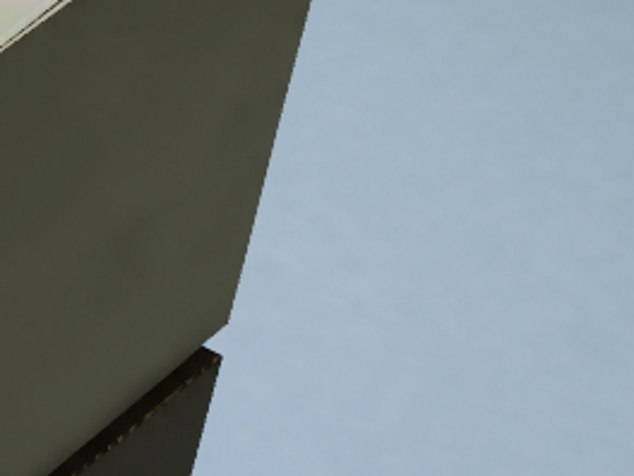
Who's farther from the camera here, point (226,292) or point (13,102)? point (226,292)
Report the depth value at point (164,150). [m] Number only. 2.04
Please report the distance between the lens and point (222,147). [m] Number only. 2.11
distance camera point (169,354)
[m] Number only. 2.17
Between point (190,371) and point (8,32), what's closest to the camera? point (8,32)
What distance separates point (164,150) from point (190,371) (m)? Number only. 0.18
